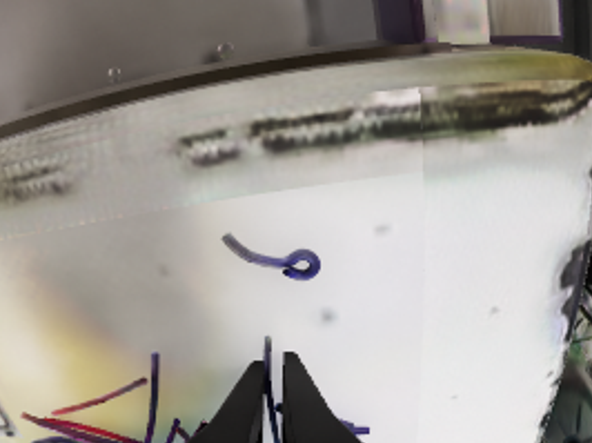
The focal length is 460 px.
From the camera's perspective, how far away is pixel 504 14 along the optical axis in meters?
0.10

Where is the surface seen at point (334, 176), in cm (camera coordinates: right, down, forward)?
(0.8, -0.9, 9.0)

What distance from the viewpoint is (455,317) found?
10.4cm

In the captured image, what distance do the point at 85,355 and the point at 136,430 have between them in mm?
30

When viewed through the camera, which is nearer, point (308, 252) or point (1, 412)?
point (308, 252)

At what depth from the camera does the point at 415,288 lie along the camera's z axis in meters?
0.10

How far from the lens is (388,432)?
0.12m

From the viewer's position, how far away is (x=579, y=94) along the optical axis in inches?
3.28

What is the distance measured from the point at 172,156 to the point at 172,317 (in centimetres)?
3.8

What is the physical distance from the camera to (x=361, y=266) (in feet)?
0.32

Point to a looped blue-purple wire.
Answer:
(274, 263)

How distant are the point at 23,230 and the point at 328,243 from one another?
70 mm

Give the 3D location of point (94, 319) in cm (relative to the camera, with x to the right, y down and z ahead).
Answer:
(-4.9, 2.3, 10.3)

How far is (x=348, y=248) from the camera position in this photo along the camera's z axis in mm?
96

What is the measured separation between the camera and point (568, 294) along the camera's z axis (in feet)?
0.34

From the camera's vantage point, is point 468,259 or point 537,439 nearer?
point 468,259

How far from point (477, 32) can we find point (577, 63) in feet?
0.08

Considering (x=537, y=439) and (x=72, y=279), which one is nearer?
(x=72, y=279)
